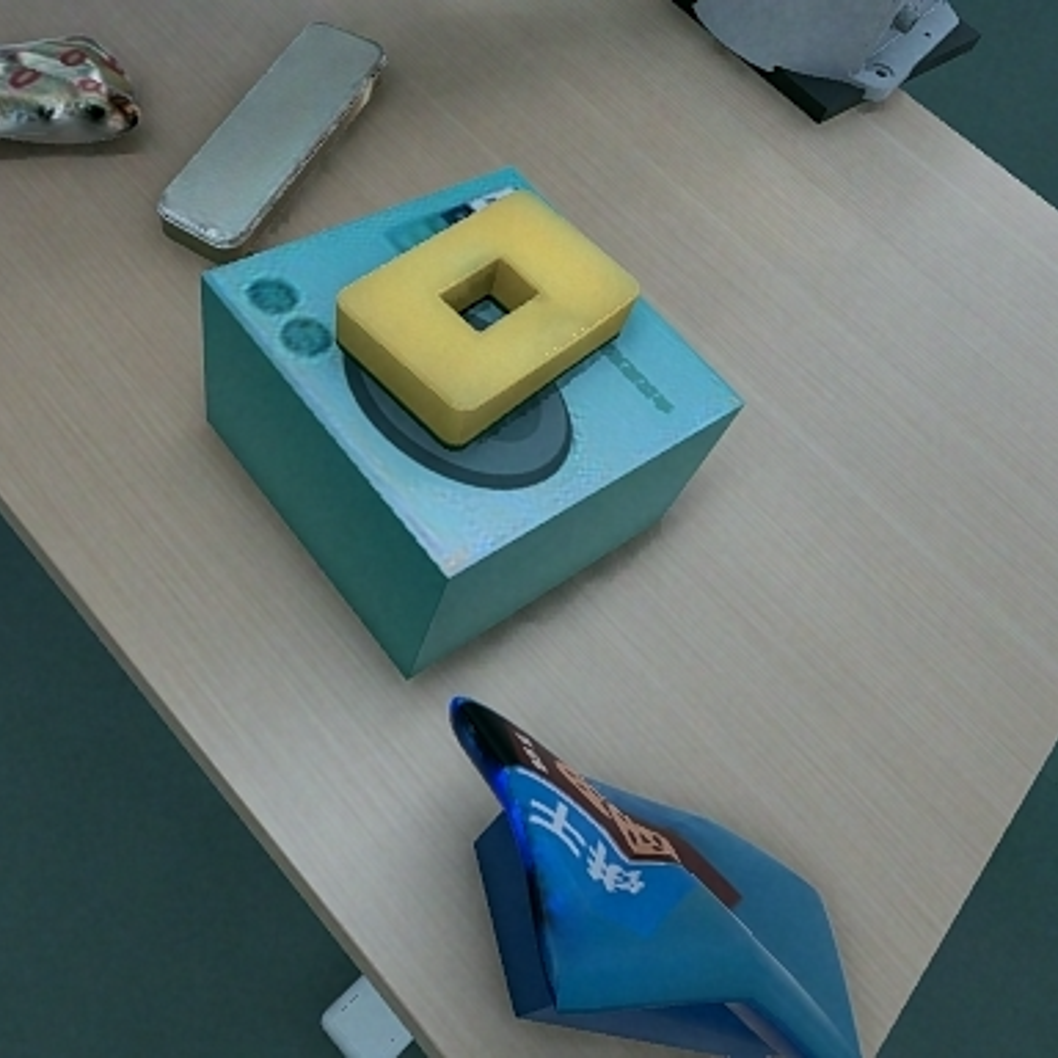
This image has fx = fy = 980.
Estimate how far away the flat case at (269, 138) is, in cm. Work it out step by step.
Actual span ≈ 4.9 cm
Edges: (234, 109), (310, 171)
Apparent span = √((310 − 234)² + (171 − 109)²) = 98 px
Depth = focal length × actual span ÷ apparent span = 980 × 4.9 ÷ 98 = 49.0 cm
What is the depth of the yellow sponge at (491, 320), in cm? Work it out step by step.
Actual span ≈ 7.0 cm
Edges: (431, 237), (542, 390)
Apparent span = √((542 − 431)² + (390 − 237)²) = 189 px
Depth = focal length × actual span ÷ apparent span = 980 × 7.0 ÷ 189 = 36.3 cm
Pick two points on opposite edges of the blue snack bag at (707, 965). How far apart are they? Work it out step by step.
Actual span ≈ 14.2 cm
Edges: (474, 847), (859, 1042)
Apparent span = √((859 − 474)² + (1042 − 847)²) = 432 px
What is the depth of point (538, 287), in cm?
36.0
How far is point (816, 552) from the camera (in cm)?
47.3
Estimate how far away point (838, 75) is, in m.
0.661
